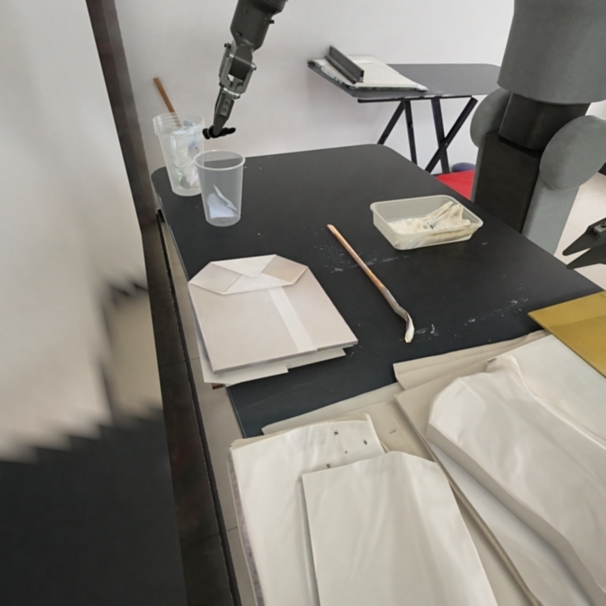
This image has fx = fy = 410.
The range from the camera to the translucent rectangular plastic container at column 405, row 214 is 30.7 inches.
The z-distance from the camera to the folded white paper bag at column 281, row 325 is 19.8 inches.
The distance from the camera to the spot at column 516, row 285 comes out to 25.2 inches.
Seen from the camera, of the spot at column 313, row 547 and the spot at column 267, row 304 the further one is the spot at column 267, row 304.
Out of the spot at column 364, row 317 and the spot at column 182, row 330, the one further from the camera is the spot at column 182, row 330.
